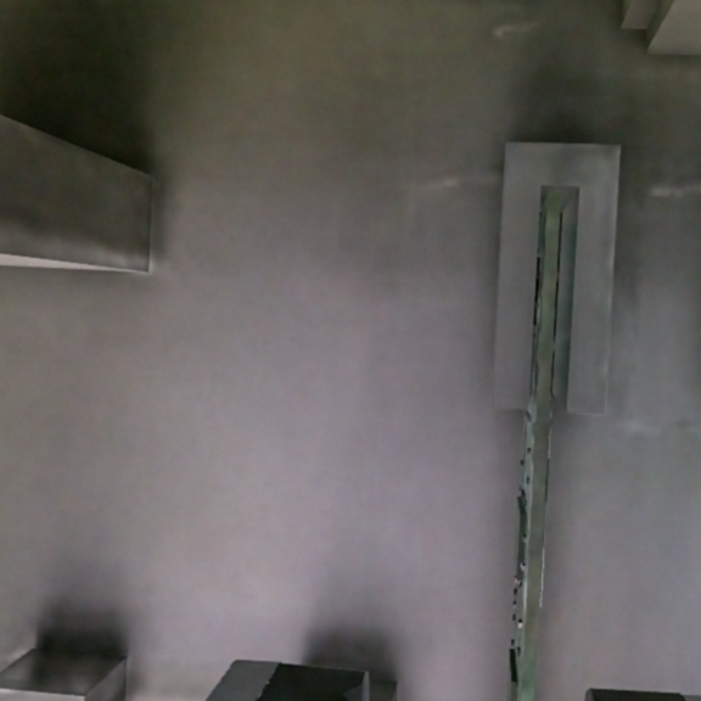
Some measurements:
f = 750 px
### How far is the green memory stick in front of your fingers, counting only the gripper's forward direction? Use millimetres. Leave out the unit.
11

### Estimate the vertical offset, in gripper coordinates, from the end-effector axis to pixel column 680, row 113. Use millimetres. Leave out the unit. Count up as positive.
79

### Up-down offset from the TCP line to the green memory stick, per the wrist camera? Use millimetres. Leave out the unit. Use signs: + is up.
54

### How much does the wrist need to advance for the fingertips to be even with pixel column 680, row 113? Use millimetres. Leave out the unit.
41

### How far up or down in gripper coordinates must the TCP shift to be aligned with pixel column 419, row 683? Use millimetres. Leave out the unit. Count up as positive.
-15

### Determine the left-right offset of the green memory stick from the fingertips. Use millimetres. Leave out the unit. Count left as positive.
-9

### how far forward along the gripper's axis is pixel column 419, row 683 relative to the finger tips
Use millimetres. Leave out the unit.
40

